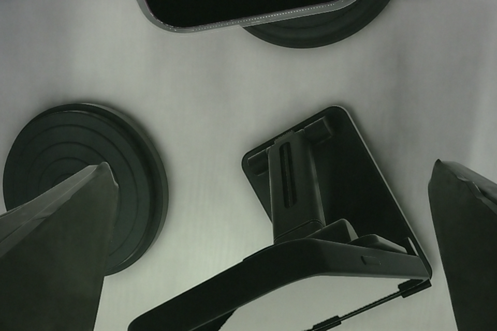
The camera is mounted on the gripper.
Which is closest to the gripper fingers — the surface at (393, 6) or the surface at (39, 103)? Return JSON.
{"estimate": "surface at (393, 6)"}
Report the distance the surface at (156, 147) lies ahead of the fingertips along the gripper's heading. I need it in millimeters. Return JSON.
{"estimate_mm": 127}
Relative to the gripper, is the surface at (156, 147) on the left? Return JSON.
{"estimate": true}
